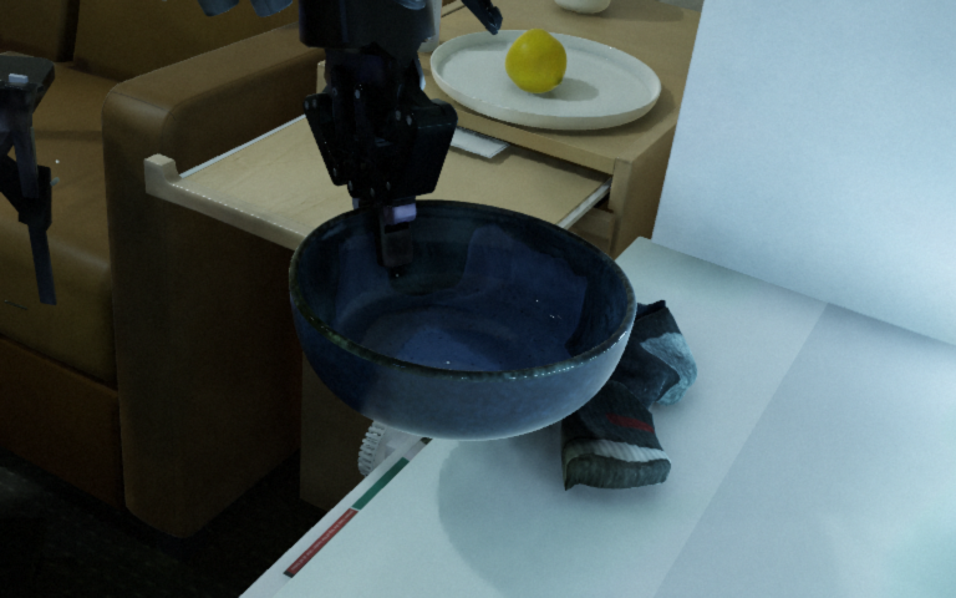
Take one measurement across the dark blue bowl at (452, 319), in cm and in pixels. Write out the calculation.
Actual size ≈ 16.8 cm
Edges: (290, 297), (626, 345)
Apparent size = √((626 − 290)² + (345 − 297)²) = 339 px
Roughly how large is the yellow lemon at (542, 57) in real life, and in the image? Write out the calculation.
Actual size ≈ 6.7 cm
Edges: (516, 84), (559, 41)
Apparent size = √((559 − 516)² + (84 − 41)²) = 61 px
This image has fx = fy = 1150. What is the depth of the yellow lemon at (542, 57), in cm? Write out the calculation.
Distance = focal length × actual size / apparent size = 1150 × 6.7 / 61 = 126.3 cm
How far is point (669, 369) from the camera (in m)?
0.715
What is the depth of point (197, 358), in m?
1.440
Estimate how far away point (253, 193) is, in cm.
110.6
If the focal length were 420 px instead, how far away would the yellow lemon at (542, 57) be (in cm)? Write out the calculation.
Distance = focal length × actual size / apparent size = 420 × 6.7 / 61 = 46.1 cm
